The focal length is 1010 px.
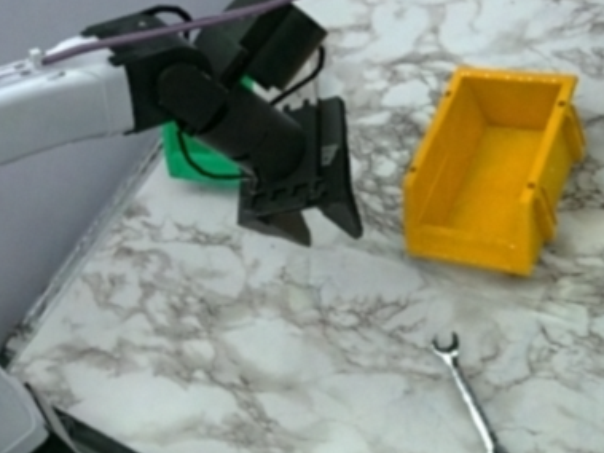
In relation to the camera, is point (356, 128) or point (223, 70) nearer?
point (223, 70)

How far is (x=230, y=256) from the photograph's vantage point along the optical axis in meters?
1.054

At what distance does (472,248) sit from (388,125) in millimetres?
233

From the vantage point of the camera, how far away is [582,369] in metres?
0.818

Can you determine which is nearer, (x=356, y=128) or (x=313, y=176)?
(x=313, y=176)

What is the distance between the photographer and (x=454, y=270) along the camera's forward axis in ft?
3.033

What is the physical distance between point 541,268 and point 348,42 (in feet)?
1.340

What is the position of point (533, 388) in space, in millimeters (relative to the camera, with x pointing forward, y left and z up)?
(827, -188, -131)

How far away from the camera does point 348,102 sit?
111.0cm

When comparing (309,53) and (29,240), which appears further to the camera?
(29,240)

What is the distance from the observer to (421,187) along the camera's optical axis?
908mm

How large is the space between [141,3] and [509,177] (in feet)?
1.712

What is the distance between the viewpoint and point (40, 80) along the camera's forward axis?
0.658 meters

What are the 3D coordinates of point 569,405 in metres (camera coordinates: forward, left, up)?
(0.805, -0.213, -0.142)

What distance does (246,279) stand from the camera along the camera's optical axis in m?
1.026

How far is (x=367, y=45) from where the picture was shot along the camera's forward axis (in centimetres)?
115.0

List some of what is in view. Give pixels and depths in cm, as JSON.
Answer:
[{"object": "orange bin", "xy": [509, 155], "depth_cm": 96.8}, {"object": "silver open-end wrench", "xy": [462, 382], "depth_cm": 85.1}]

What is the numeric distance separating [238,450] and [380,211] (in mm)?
268
